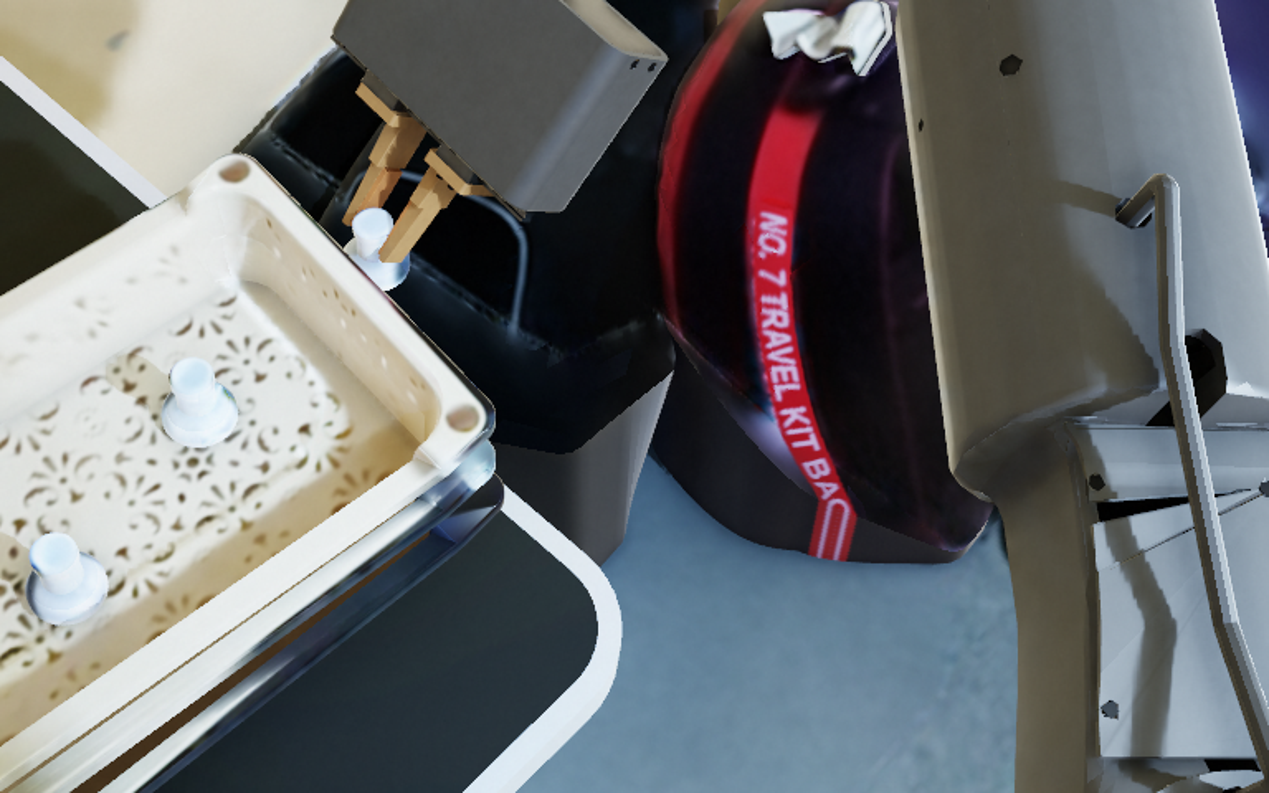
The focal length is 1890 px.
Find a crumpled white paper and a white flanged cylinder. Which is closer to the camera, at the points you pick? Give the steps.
Crumpled white paper: pixel (788, 30), depth ≈ 150.3 cm
White flanged cylinder: pixel (57, 600), depth ≈ 78.5 cm
Compare the depths: 78.5 < 150.3
Closer: white flanged cylinder
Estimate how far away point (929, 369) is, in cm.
161.1
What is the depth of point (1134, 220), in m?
0.382
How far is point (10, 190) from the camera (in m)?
0.997
